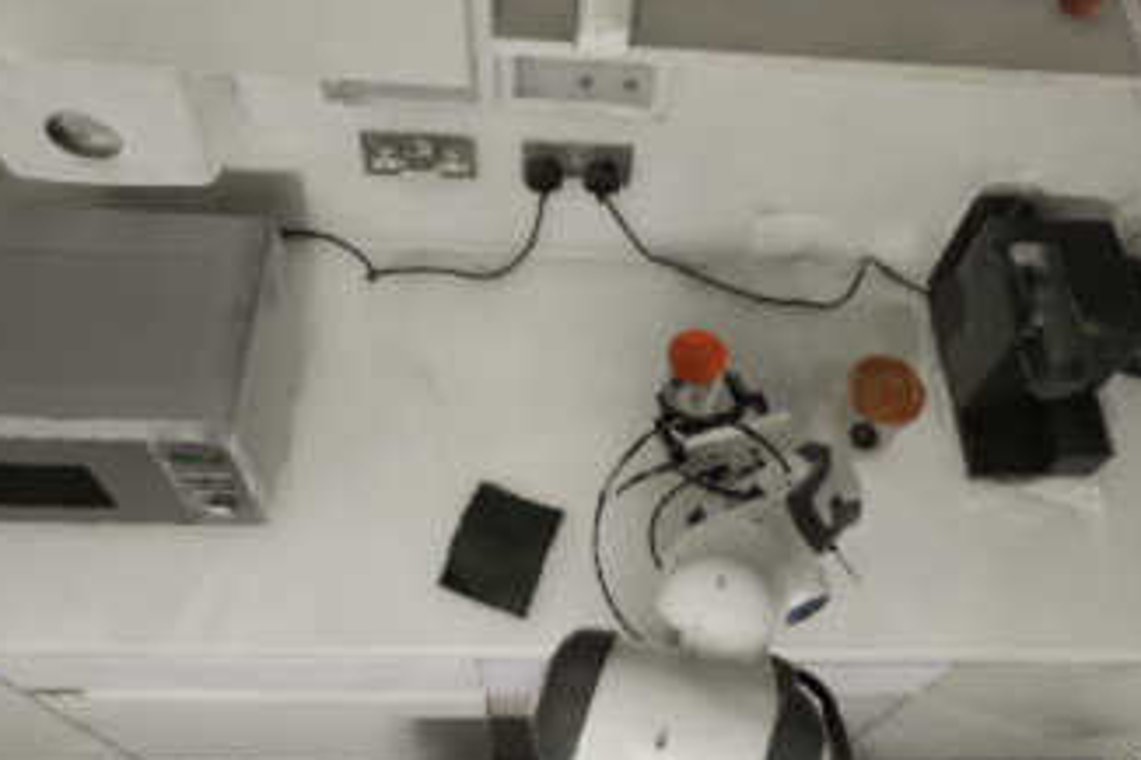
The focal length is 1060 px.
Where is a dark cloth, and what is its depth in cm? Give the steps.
Location: (481, 569)
Edges: (480, 602), (519, 497)
Apparent size = √((519 - 480)² + (602 - 497)²) = 112 px
True size ≈ 13.8 cm
Depth = focal length × true size / apparent size = 1060 × 13.8 / 112 = 130.6 cm
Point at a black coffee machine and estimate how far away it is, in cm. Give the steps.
Location: (1023, 404)
Edges: (1041, 221), (1041, 479)
Apparent size = 479 - 221 = 258 px
True size ≈ 34.9 cm
Depth = focal length × true size / apparent size = 1060 × 34.9 / 258 = 143.4 cm
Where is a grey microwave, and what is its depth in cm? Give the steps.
Location: (54, 313)
Edges: (31, 521), (46, 207)
Apparent size = √((46 - 31)² + (521 - 207)²) = 314 px
True size ≈ 36.6 cm
Depth = focal length × true size / apparent size = 1060 × 36.6 / 314 = 123.6 cm
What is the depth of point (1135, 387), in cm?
154.8
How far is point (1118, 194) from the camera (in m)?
1.479
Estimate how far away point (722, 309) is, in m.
1.548
